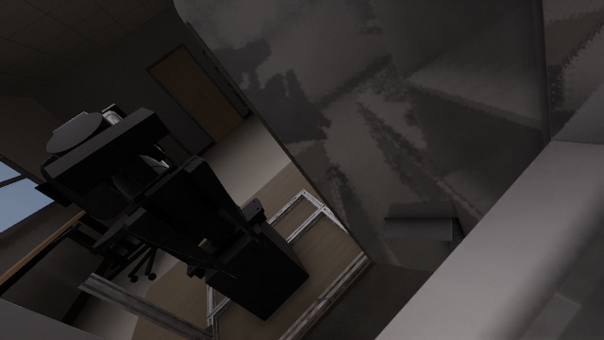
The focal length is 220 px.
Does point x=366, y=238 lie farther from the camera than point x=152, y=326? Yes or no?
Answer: No.
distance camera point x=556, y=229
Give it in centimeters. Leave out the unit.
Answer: 11.1
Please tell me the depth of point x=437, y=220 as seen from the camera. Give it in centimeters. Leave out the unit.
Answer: 25.8
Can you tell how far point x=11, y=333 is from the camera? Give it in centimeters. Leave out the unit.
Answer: 5.0
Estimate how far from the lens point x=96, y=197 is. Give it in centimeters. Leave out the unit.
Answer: 159.5
